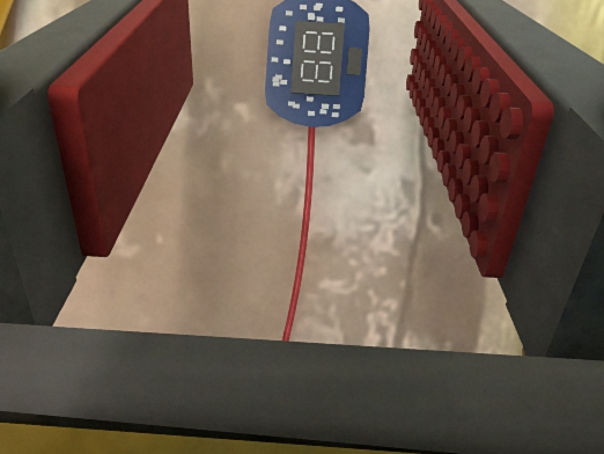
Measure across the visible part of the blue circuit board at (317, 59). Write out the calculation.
Actual size ≈ 2.3 cm
Opposite edges: (267, 55), (366, 63)
Size in the image = sqrt((366 - 267)^2 + (63 - 55)^2) = 99 px
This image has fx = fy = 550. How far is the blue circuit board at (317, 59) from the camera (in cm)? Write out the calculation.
Distance from the camera = focal length * actual size / size in the image = 550 * 2.3 / 99 = 12.8 cm
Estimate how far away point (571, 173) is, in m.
0.047
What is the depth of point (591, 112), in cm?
4.7
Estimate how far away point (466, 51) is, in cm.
7.0
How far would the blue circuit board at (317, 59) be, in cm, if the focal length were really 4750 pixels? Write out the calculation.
Distance from the camera = focal length * actual size / size in the image = 4750 * 2.3 / 99 = 110.4 cm
